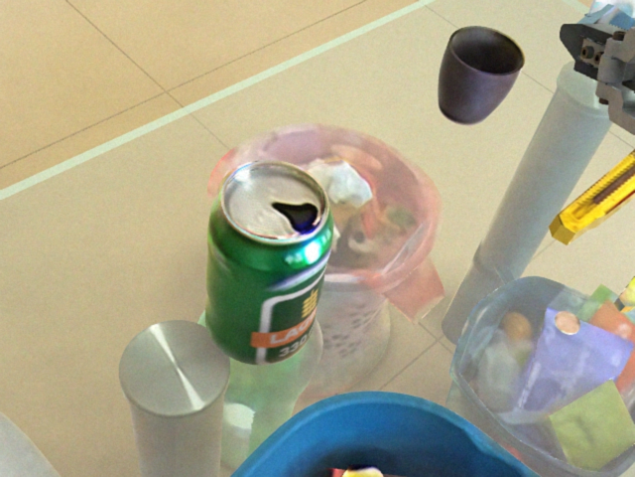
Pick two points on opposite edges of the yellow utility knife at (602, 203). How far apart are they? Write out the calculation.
Real size ≈ 2.6 cm
Opposite edges: (589, 187), (612, 215)
Size in the image = √((612 − 589)² + (215 − 187)²) = 36 px
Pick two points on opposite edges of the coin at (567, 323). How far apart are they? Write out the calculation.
Real size ≈ 1.7 cm
Opposite edges: (557, 313), (576, 331)
Size in the image = √((576 − 557)² + (331 − 313)²) = 26 px
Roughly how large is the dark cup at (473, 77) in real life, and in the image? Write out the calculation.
Real size ≈ 8.0 cm
Opposite edges: (452, 121), (497, 30)
Size in the image = √((497 − 452)² + (121 − 30)²) = 102 px
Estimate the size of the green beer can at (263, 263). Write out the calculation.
Real size ≈ 11.9 cm
Opposite edges: (244, 362), (284, 162)
Size in the image = √((284 − 244)² + (362 − 162)²) = 204 px
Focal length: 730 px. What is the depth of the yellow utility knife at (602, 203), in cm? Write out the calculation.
Depth = focal length × real size ÷ size in the image = 730 × 2.6 ÷ 36 = 52.7 cm
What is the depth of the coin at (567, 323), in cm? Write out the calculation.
Depth = focal length × real size ÷ size in the image = 730 × 1.7 ÷ 26 = 47.7 cm
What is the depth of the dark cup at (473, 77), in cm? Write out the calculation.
Depth = focal length × real size ÷ size in the image = 730 × 8.0 ÷ 102 = 57.3 cm
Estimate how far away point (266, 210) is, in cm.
36.5
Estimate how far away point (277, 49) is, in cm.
131.6
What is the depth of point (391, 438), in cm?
35.4
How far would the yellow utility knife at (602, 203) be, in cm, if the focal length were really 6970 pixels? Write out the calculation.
Depth = focal length × real size ÷ size in the image = 6970 × 2.6 ÷ 36 = 503.4 cm
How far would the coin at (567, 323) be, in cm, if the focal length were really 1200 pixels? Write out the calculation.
Depth = focal length × real size ÷ size in the image = 1200 × 1.7 ÷ 26 = 78.5 cm
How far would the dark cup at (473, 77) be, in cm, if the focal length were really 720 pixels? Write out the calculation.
Depth = focal length × real size ÷ size in the image = 720 × 8.0 ÷ 102 = 56.5 cm
